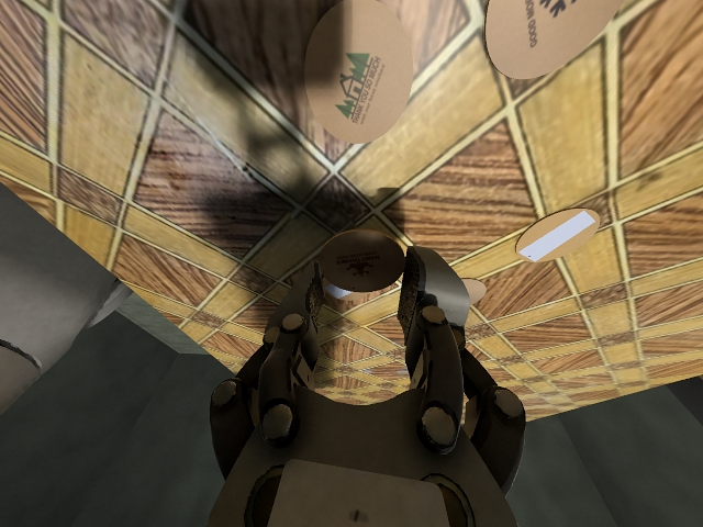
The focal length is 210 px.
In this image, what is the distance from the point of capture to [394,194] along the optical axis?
0.482 feet

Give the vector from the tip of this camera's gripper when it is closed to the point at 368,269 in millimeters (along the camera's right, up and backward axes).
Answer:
(4, -4, 1)

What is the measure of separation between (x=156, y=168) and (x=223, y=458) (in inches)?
6.85

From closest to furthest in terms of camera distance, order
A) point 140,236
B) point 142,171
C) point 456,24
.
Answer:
point 456,24, point 142,171, point 140,236

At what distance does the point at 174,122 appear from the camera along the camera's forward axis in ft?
0.395

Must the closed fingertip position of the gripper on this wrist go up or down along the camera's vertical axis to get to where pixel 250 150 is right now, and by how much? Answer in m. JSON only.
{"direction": "up", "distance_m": 0.071}

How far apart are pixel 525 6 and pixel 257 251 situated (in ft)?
0.701

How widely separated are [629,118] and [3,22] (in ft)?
1.023

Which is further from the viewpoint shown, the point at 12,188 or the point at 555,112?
the point at 12,188

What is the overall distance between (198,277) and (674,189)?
0.394m

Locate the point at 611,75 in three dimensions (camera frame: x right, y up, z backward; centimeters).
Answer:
(12.5, 9.1, -9.9)

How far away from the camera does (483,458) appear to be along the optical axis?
0.057 metres

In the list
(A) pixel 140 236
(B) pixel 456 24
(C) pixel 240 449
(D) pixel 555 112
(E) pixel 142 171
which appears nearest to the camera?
(C) pixel 240 449

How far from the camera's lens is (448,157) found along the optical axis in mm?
128

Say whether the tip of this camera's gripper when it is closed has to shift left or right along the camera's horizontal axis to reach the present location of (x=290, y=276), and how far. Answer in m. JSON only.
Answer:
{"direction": "left", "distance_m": 0.070}

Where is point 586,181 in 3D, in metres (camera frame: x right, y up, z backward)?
(0.154, 0.054, -0.135)

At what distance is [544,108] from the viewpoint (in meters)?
0.109

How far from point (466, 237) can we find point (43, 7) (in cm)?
26.1

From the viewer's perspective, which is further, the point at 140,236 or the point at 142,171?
the point at 140,236

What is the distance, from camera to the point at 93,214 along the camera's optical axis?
0.169 m

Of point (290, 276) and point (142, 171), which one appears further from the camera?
point (290, 276)

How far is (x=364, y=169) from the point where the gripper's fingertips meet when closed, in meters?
0.062

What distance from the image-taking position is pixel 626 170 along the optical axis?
129mm

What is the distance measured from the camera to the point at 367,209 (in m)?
0.156

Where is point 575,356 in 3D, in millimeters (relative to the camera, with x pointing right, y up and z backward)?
(353, -146, -325)

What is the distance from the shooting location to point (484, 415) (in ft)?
0.212

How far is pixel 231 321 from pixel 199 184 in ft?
0.674
